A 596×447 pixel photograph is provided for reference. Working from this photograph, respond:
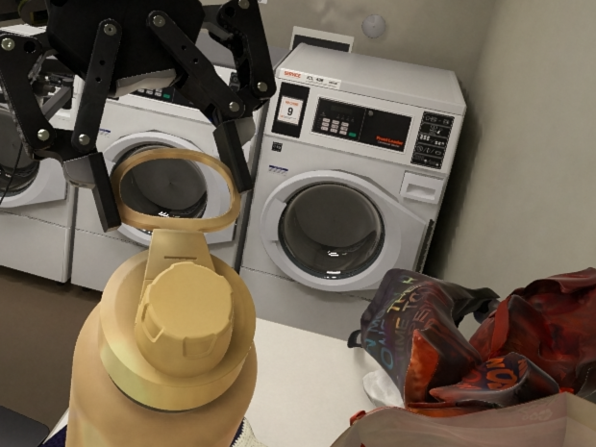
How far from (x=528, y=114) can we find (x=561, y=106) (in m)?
0.30

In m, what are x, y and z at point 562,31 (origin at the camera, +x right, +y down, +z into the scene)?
(0.651, -0.478, 1.733)

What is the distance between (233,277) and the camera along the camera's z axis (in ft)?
1.08

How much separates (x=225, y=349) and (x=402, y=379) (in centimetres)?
79.1

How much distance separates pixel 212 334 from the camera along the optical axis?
0.916 ft

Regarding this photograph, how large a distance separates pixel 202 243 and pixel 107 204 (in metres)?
0.05

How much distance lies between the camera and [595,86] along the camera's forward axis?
1.40 m

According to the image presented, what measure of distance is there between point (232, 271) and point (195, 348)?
0.06 meters

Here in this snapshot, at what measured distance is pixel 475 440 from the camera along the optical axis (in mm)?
662

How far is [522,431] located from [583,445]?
5.3 centimetres

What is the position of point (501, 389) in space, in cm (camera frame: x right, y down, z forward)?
(26.1, 21.4, 93.6)

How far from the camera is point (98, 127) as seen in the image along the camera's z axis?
324 mm

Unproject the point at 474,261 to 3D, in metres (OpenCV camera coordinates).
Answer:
(0.536, 0.114, 2.179)

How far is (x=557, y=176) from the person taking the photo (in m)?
1.53

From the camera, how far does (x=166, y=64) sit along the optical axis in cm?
34.3

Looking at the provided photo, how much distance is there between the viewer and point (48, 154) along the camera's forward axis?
32.6 cm

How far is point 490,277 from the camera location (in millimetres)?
1926
